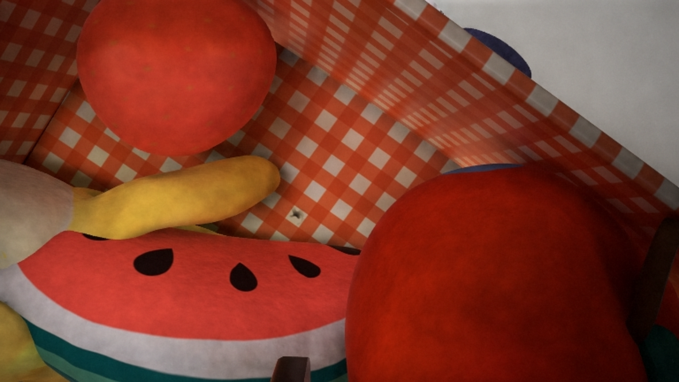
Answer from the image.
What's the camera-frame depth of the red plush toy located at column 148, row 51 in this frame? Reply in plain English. 177 millimeters.
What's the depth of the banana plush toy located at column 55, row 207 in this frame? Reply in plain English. 196 millimeters.
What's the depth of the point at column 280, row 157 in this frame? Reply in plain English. 240 millimeters.
